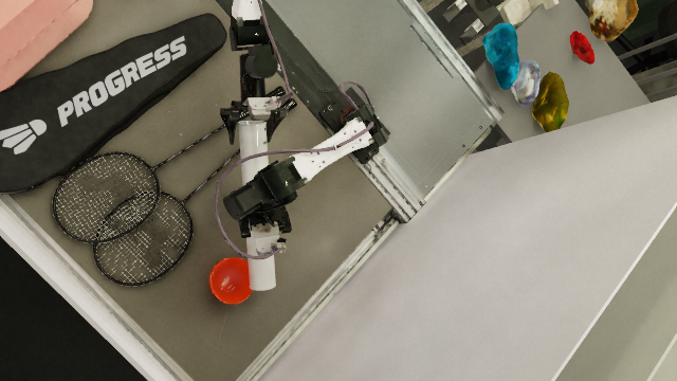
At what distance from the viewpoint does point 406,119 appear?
187.0cm

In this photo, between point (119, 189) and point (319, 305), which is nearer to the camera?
point (119, 189)

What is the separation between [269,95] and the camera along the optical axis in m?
1.689

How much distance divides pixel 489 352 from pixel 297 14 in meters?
1.140

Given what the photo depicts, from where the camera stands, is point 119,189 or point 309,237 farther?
point 309,237

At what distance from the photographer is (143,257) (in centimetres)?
154.3

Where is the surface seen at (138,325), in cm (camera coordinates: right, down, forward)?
(-49.1, 33.0, 152.7)

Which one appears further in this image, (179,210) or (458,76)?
(458,76)

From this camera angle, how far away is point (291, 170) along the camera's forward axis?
1.277 m

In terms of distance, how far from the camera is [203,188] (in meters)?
1.618

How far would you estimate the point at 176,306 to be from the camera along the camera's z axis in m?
1.559

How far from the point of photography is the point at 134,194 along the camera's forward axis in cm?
155.2

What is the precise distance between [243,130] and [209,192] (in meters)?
0.259

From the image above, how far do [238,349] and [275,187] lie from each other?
21.49 inches

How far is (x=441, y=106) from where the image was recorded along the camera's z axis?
192.2 centimetres

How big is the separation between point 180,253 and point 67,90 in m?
0.477

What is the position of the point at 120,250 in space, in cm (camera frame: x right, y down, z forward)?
(-53.4, 14.6, 152.4)
